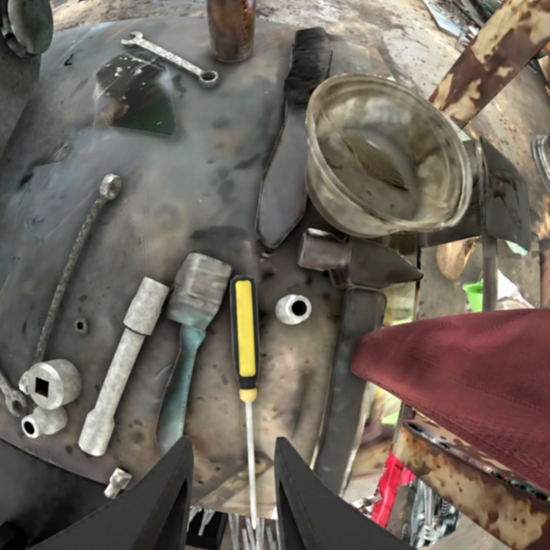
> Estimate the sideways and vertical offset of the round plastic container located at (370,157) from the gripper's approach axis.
Right: 101 mm and up: 116 mm
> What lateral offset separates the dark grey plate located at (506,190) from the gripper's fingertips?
Right: 274 mm
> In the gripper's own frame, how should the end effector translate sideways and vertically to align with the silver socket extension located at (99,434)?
Left: 102 mm and down: 80 mm
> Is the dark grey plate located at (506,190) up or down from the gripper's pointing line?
Up
